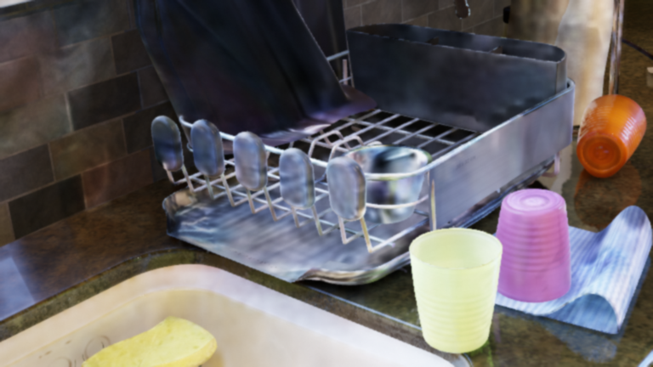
Between pixel column 121, row 259 and the paper towel stand seen at column 611, row 83, the one more in the foreground is pixel column 121, row 259.
The blue striped cloth seen at column 603, row 258 appears at a camera distance of thirty-five inches.
In the real scene, the orange plastic tumbler seen at column 609, row 123 and the yellow green plastic cup seen at column 456, row 262 are separated by fourteen inches, point to point.
The Euclidean distance from pixel column 547, row 166 to pixel column 571, row 242 measures six inches.
The orange plastic tumbler seen at column 609, row 123 lies at roughly forty-three inches from the camera.
Looking through the camera, the yellow green plastic cup seen at column 456, row 262 is about thirty-three inches away.
